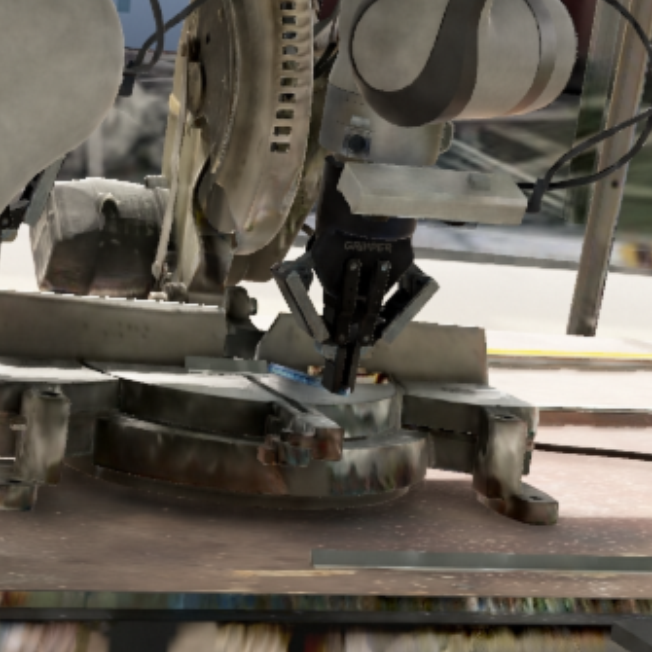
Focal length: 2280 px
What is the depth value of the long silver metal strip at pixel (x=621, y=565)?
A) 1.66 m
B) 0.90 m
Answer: A
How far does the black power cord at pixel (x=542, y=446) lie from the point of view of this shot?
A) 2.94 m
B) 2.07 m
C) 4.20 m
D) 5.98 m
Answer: B
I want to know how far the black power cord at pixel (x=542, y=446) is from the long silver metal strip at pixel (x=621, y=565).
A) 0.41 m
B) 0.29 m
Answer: A
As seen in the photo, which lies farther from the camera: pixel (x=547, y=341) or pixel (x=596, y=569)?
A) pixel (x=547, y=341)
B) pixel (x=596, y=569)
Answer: A
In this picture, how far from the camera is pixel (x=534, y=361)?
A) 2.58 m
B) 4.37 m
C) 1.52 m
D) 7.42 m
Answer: A
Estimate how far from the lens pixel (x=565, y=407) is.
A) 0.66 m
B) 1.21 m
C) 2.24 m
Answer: C
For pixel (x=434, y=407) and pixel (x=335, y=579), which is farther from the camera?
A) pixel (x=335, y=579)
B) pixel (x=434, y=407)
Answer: B
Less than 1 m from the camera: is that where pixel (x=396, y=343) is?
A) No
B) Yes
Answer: A
